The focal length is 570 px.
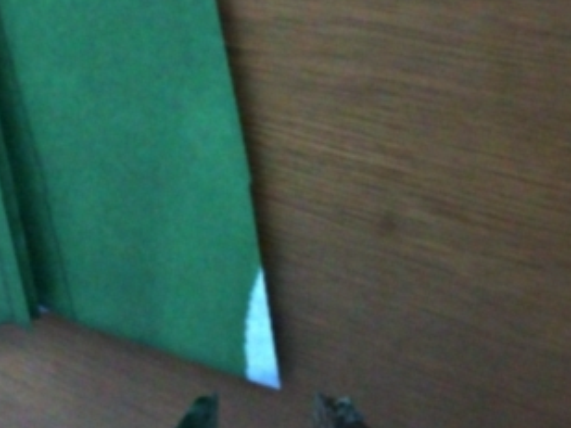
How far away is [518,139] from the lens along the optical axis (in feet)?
0.49

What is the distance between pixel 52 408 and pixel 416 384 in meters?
0.15

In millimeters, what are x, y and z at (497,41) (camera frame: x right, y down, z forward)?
(52, -43, 145)

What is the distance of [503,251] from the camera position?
161mm

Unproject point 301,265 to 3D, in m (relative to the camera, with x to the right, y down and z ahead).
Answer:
(0.004, 0.016, 0.182)

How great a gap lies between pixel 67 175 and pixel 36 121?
0.070 ft

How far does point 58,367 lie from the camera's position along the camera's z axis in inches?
9.17

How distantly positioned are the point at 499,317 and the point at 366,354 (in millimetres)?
41

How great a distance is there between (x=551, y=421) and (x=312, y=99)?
0.11m

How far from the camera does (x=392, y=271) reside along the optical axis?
0.17 m

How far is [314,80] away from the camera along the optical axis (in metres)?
0.16

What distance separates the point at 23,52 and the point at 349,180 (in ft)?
0.38

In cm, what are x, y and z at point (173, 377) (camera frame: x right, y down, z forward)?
(-4.2, 6.1, 21.4)

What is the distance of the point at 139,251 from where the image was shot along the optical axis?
7.43 inches

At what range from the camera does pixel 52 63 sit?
17.6 centimetres

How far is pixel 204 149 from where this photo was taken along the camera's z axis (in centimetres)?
17.0

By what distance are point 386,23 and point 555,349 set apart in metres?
0.10

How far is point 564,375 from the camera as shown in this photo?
0.17 m
